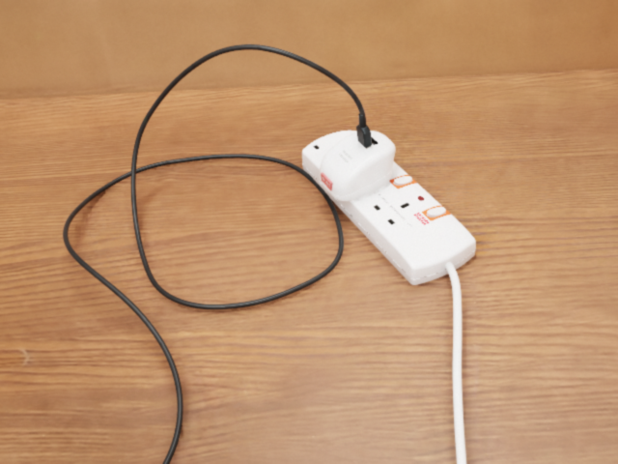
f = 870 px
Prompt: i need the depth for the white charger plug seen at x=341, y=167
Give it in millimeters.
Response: About 773 mm.

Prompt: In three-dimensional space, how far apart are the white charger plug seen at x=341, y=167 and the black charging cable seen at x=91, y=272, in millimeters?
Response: ~233 mm

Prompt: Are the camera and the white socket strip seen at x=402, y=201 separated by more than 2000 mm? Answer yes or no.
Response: no

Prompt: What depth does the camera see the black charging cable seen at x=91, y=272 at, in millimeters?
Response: I'd estimate 715 mm.

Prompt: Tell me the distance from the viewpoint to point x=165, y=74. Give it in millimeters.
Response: Its depth is about 967 mm.

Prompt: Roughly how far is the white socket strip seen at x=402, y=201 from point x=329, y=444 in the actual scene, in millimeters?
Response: The distance is about 245 mm.

